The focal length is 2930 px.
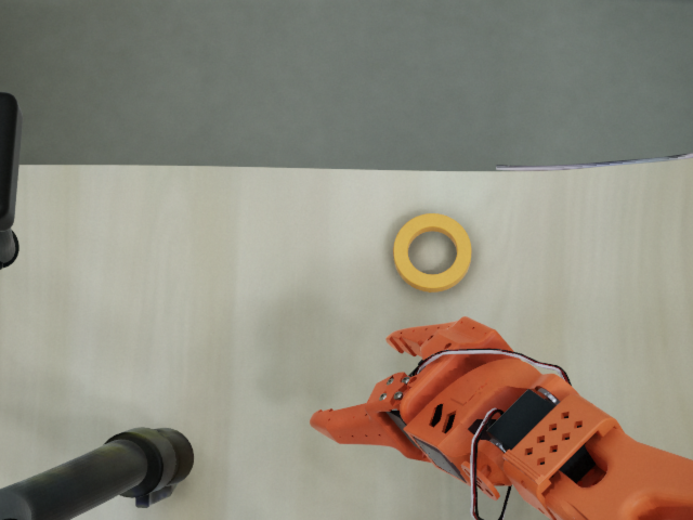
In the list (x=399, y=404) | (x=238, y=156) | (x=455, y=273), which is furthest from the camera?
(x=238, y=156)

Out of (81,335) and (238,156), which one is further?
(238,156)

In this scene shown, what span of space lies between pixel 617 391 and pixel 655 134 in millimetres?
841

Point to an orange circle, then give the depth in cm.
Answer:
(401, 257), 158.8 cm

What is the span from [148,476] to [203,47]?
3.258ft

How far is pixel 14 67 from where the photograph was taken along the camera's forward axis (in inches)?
95.27

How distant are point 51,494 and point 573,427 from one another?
0.245 metres

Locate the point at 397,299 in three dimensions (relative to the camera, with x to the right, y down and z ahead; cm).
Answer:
(2.8, 2.1, 159.1)

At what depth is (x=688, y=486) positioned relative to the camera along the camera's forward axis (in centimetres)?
131.8

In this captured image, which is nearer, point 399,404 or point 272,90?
point 399,404

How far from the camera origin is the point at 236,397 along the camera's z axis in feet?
5.178

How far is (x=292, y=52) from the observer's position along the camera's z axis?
241.8cm

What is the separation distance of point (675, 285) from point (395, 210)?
0.157m

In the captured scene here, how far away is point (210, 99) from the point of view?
2.408 metres

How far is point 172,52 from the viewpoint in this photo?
2420 mm

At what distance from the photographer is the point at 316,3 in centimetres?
242.9

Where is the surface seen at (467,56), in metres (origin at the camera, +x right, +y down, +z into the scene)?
(0.099, -0.167, 2.413)

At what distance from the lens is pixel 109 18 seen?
7.971ft
